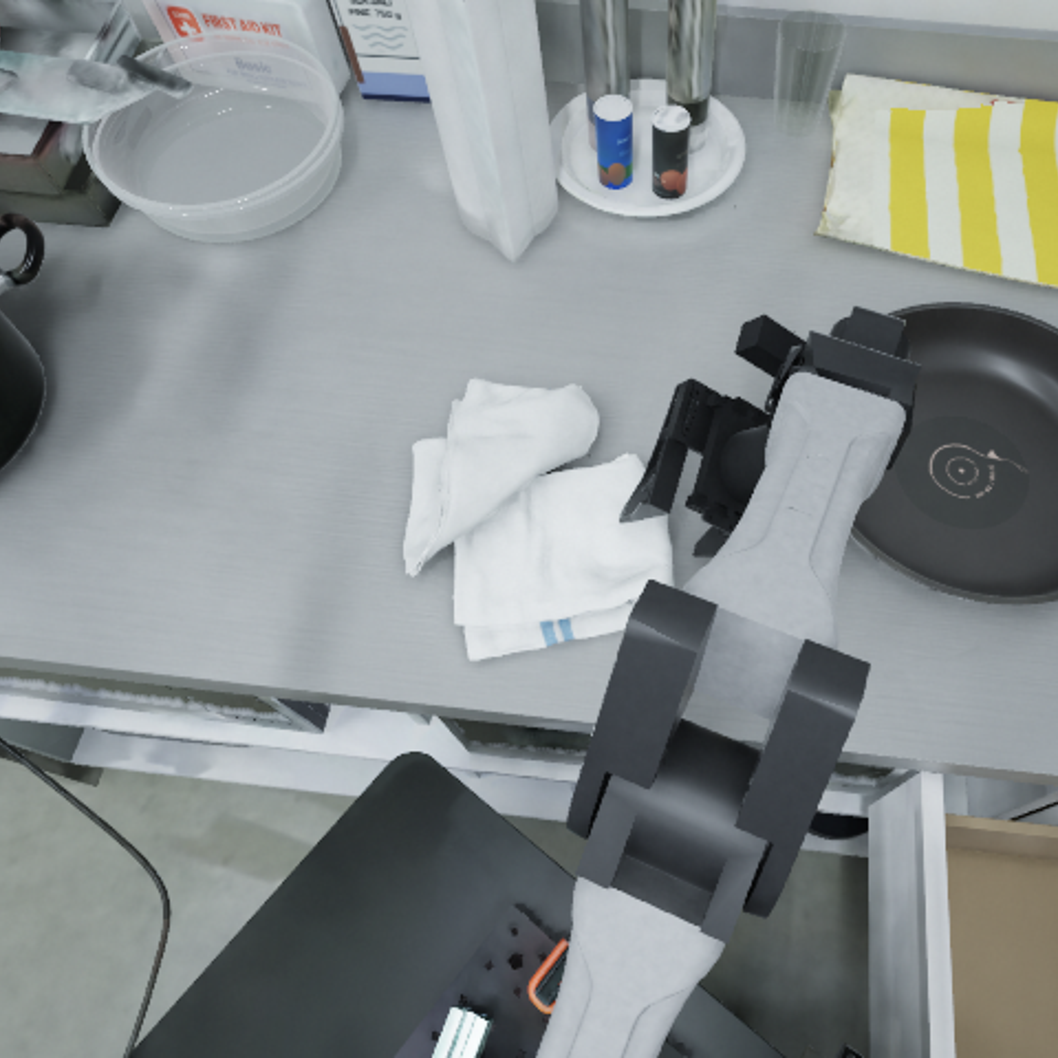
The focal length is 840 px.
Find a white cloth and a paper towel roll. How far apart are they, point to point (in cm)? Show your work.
White cloth: at (505, 430), depth ≈ 73.9 cm
Paper towel roll: at (497, 111), depth ≈ 75.8 cm
Difference in the image plane ≈ 29.0 cm
Depth difference = 75.8 - 73.9 = 1.9 cm
Distance = √(difference in the image plane² + depth difference²) = √(29.0² + 1.9²) = 29.1 cm
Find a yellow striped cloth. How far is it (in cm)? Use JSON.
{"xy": [986, 219], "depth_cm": 93.4}
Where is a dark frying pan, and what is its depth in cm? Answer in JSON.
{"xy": [970, 499], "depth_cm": 77.5}
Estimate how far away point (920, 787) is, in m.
0.706
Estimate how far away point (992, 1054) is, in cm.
75.5
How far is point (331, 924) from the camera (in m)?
0.580
